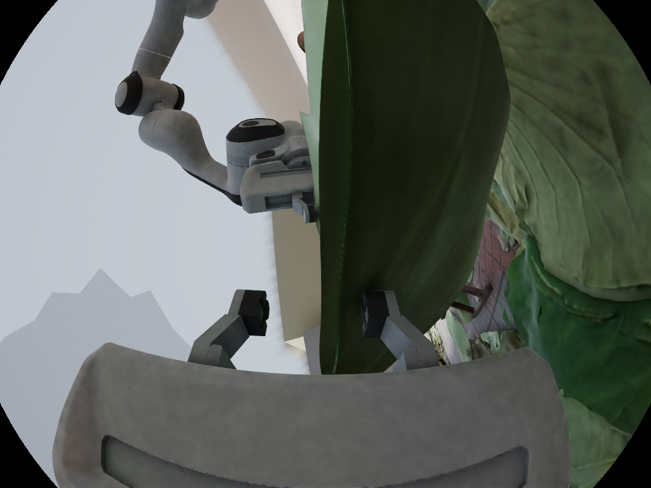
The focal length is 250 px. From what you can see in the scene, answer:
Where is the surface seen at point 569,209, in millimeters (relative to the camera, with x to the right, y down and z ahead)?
(298, -42, 198)

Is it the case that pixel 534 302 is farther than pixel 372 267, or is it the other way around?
pixel 534 302

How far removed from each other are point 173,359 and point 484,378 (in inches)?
4.48

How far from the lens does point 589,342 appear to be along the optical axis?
0.176 meters

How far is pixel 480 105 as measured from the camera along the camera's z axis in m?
0.093

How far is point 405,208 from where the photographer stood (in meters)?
0.102

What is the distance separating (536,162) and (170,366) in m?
0.384

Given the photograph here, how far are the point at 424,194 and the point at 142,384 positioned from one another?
13.7 cm

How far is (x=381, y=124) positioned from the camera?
0.076 meters

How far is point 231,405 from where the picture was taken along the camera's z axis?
0.063 metres

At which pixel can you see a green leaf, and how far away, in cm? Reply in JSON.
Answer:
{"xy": [512, 182], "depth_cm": 30.1}

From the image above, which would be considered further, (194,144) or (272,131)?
(194,144)

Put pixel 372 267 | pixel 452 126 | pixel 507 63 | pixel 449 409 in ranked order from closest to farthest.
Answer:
1. pixel 449 409
2. pixel 452 126
3. pixel 372 267
4. pixel 507 63

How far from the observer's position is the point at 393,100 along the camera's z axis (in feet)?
0.238

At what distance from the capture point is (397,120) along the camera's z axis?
0.254 feet

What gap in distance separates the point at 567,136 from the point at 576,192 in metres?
0.072

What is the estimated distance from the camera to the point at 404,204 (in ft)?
0.330

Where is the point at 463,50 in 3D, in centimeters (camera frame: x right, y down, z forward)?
(5.7, -8.0, 7.0)
